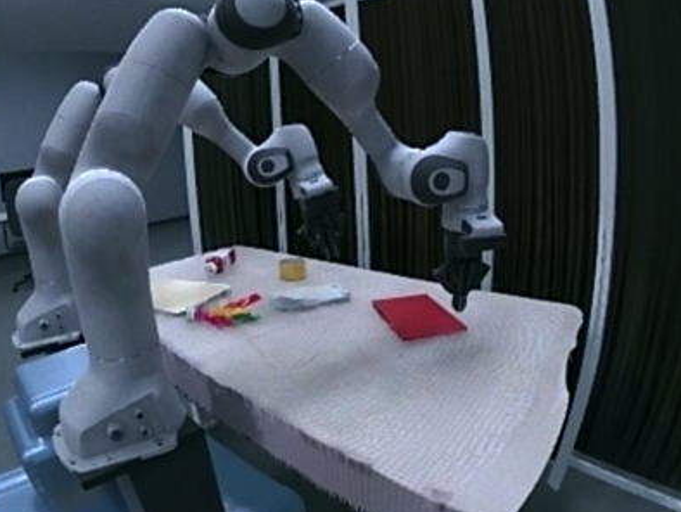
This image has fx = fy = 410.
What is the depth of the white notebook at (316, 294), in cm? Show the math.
Physical size ≈ 20.5 cm
Edges: (271, 301), (345, 290)
Apparent size = √((345 - 271)² + (301 - 290)²) = 75 px
Depth = focal length · physical size / apparent size = 410 · 20.5 / 75 = 112.1 cm
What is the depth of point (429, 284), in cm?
116.1
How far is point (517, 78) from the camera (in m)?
1.066
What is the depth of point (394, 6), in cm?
135.4
